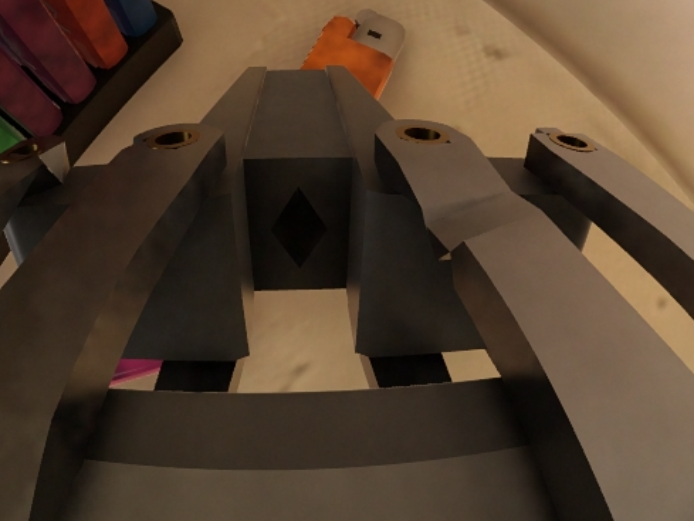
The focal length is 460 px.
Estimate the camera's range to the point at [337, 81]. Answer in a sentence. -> From the viewpoint of this photo, the point at [337, 81] is 0.087 metres away.
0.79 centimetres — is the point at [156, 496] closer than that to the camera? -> nope
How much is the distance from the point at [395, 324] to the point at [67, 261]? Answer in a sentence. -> Between the point at [395, 324] and the point at [67, 261], the distance is 0.039 metres.
